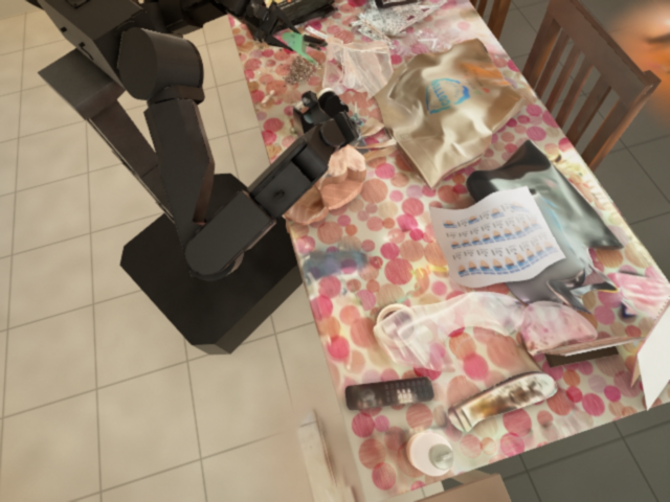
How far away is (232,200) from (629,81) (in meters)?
0.986

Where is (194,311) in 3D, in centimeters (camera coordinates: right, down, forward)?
(-54.3, 23.2, 153.3)

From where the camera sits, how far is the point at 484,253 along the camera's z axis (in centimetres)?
99.2

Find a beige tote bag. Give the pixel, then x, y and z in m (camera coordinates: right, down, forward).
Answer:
(440,140), at (0.299, -0.313, 1.129)

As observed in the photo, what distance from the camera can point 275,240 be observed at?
1.641m

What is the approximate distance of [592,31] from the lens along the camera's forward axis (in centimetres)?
102.8

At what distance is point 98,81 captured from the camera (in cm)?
82.8

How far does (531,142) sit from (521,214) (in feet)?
0.747

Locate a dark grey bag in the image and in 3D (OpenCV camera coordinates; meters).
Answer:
[556,199], at (0.581, -0.136, 1.044)

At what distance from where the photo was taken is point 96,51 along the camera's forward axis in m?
0.750

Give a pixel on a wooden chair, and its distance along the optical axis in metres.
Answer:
(573, 18), 1.073 metres

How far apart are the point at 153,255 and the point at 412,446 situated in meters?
1.312

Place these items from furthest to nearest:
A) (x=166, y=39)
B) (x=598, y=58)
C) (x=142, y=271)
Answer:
(x=142, y=271)
(x=598, y=58)
(x=166, y=39)

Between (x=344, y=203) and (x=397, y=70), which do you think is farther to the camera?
(x=397, y=70)

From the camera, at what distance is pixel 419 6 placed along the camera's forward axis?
1422 millimetres

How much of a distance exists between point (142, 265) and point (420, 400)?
126.2 cm

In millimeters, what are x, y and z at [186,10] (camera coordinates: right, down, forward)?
(-417, -676, 1119)

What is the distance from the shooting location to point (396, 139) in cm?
117.3

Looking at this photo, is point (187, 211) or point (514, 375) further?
point (514, 375)

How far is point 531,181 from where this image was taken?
105.9cm
